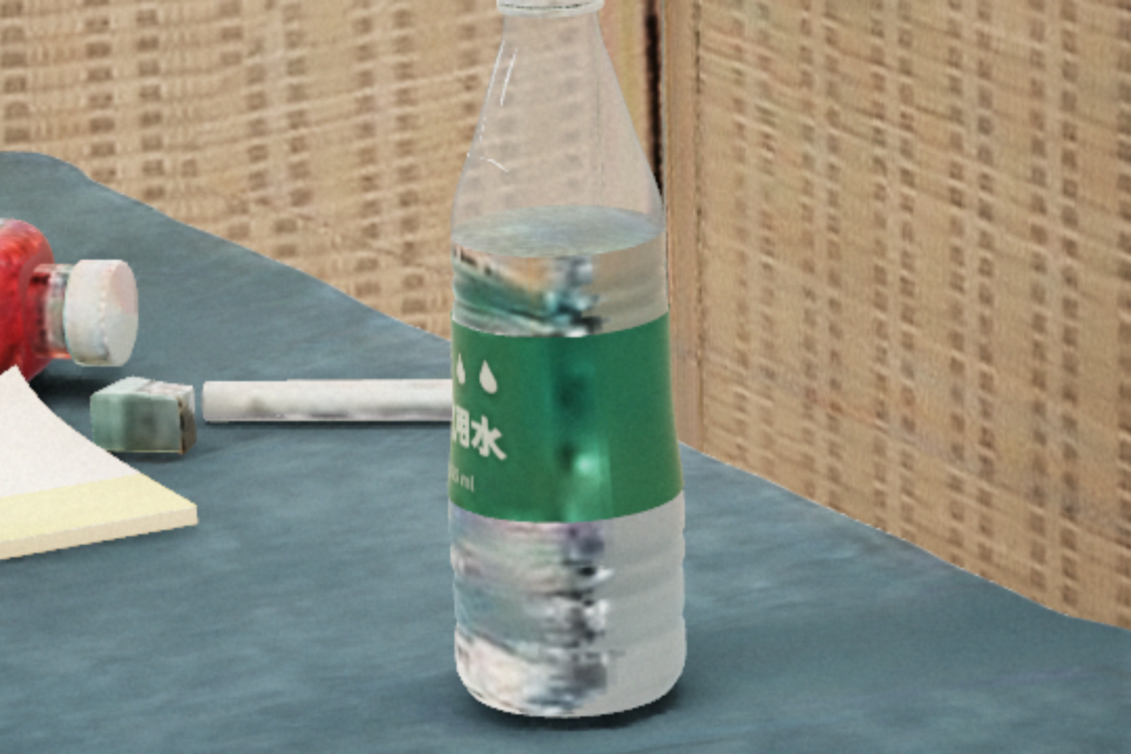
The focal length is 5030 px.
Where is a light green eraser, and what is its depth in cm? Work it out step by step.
Position in the image: (141, 401)
Edges: (92, 413), (194, 417)
Size in the image = sqrt((194 - 92)**2 + (417 - 413)**2) = 102 px
Real size ~ 3.6 cm
Depth = focal length * real size / size in the image = 5030 * 3.6 / 102 = 177.5 cm
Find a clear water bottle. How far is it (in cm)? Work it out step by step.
Position in the image: (524, 352)
Edges: (566, 16), (566, 715)
Size in the image = 715 - 16 = 699 px
Real size ~ 20.3 cm
Depth = focal length * real size / size in the image = 5030 * 20.3 / 699 = 146.1 cm
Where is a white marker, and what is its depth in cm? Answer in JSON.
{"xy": [264, 401], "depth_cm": 177.9}
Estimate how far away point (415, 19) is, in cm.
239.5
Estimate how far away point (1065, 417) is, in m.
2.177
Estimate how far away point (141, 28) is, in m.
2.363
